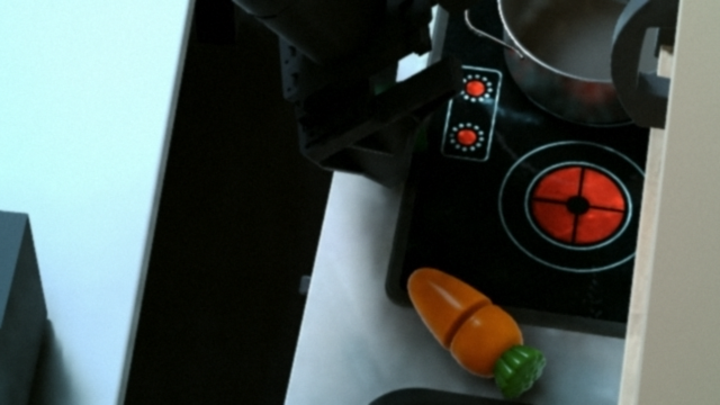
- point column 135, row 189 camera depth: 1.48 m
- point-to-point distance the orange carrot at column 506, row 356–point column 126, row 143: 0.37 m
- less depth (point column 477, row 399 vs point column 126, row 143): Point column 477, row 399
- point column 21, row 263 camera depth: 1.33 m
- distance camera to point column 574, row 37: 1.41 m
